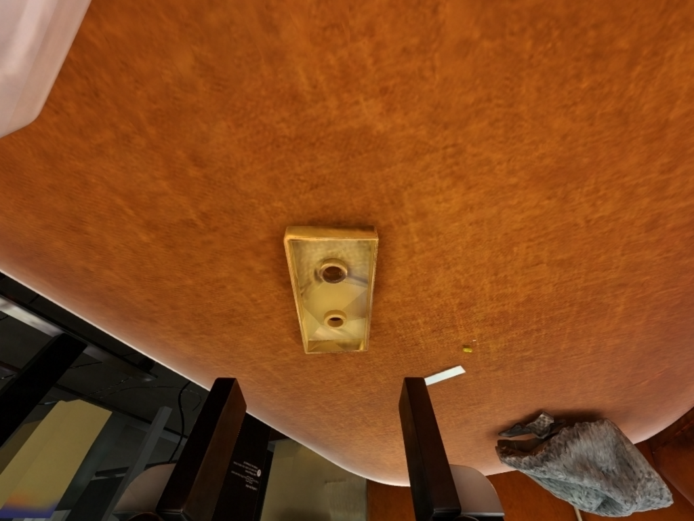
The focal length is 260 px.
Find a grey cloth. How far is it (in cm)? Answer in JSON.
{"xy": [602, 472], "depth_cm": 24.6}
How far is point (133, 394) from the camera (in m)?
1.25
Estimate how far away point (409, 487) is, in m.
0.52
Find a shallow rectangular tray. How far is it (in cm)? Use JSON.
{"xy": [348, 254], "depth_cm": 12.5}
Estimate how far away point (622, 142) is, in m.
0.10
